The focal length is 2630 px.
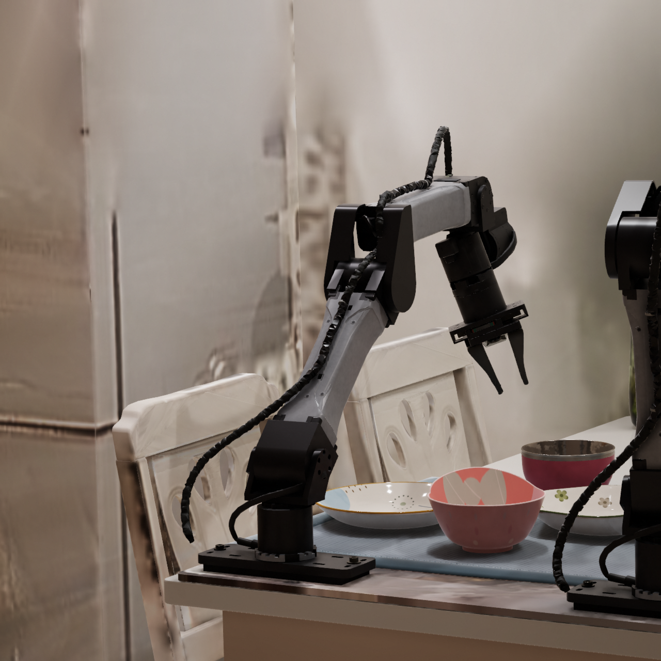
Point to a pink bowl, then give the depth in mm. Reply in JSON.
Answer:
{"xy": [472, 494], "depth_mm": 3101}

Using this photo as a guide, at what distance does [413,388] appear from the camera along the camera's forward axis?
12.161 ft

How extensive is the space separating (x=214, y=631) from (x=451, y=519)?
38.4 cm

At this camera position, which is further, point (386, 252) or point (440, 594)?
point (386, 252)

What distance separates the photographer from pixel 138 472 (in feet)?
10.229

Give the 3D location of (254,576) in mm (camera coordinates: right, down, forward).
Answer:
(-84, 275, 2940)

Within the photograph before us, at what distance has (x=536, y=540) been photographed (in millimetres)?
3081

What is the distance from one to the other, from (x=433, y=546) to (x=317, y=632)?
0.222 m

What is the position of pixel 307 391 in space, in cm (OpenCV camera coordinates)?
(-2.6, 6.9, 298.6)

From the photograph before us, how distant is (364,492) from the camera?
329.1 cm

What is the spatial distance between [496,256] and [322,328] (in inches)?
14.81

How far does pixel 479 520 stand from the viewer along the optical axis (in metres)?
2.982

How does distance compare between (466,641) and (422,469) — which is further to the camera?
(422,469)

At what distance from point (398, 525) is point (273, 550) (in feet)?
0.841

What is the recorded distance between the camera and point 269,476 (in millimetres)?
2943

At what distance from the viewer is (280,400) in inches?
117.22

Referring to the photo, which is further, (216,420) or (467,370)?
(467,370)

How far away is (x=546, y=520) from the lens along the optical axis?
3106 mm
